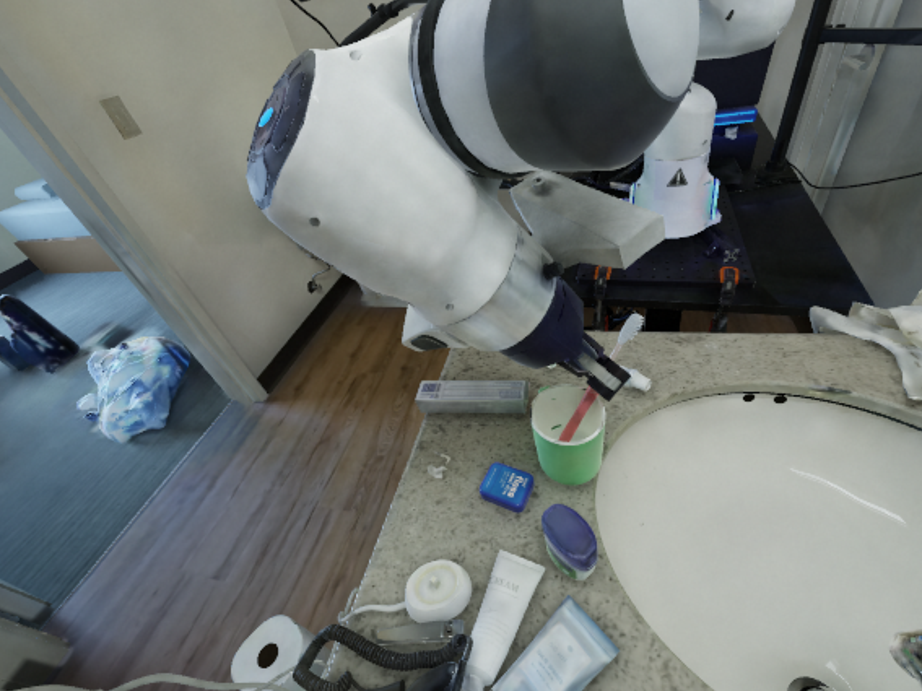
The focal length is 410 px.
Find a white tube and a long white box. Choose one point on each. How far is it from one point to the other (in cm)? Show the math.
White tube: at (508, 569), depth ≈ 38.1 cm
Long white box: at (483, 399), depth ≈ 52.3 cm
Gap in the image plane ≈ 13.5 cm
Depth gap = 52.3 - 38.1 = 14.2 cm
Straight-line distance = √(gap in the image plane² + depth gap²) = √(13.5² + 14.2²) = 19.6 cm
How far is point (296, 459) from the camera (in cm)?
159.5
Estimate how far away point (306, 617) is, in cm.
116.6
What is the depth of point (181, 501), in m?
1.530
